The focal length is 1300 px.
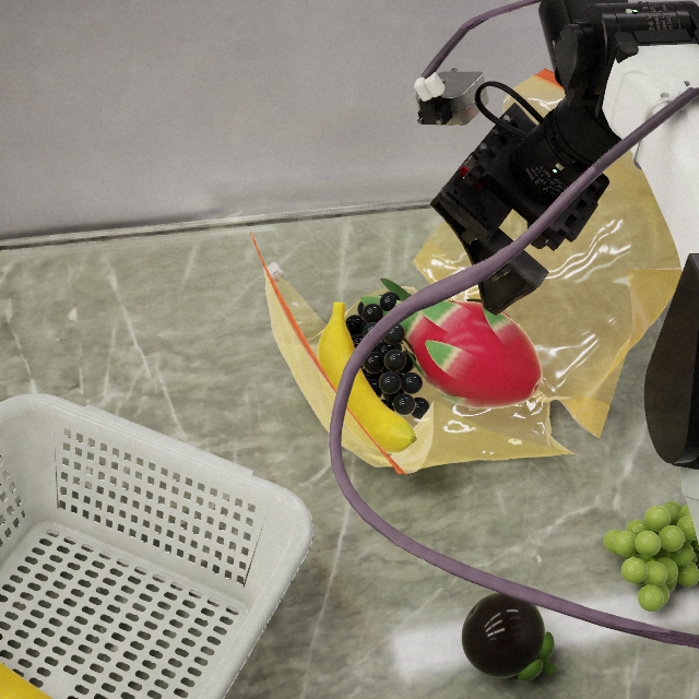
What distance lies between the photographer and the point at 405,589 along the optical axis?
39.20 inches

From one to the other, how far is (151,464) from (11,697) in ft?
0.84

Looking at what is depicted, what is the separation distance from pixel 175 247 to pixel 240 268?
7.1 centimetres

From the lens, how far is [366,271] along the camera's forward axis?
1.25 meters

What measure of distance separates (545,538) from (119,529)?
338mm

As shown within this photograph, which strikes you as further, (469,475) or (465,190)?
(469,475)

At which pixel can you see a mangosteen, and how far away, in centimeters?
(518, 631), 90.6 centimeters

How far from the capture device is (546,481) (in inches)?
42.46

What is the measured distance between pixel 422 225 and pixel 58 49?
39.4 centimetres

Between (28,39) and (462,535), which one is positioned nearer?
(462,535)

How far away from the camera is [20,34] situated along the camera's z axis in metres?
1.12

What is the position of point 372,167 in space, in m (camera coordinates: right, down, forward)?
(0.024, -0.182, 1.302)

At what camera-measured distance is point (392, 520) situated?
3.419 feet

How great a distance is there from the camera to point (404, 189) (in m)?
1.33

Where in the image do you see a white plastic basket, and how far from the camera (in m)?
[295, 525], 0.902 m

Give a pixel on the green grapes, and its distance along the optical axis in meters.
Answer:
[649,542], 0.961 meters

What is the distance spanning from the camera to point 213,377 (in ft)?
3.76

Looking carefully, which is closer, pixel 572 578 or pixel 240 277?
pixel 572 578

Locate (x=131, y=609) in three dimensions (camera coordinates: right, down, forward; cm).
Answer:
(-16.2, 19.3, 96.2)

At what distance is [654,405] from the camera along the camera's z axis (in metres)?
0.74
